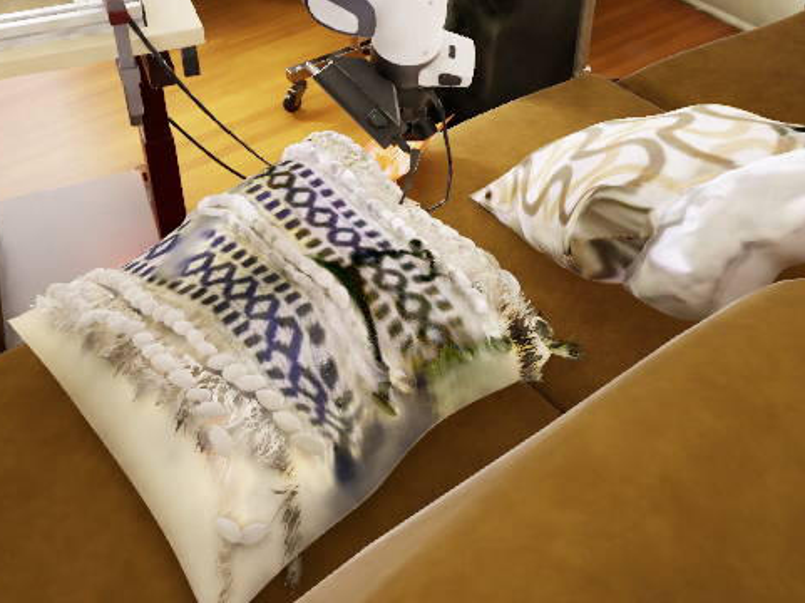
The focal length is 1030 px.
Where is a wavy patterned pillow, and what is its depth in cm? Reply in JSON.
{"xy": [551, 196], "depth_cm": 122.3}
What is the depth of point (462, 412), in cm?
115.7
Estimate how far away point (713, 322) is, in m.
0.747
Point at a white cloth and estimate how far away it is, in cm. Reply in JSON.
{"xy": [750, 247], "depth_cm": 95.9}
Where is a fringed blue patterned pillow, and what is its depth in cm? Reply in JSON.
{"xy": [275, 416], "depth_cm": 98.9}
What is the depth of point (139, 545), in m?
1.025
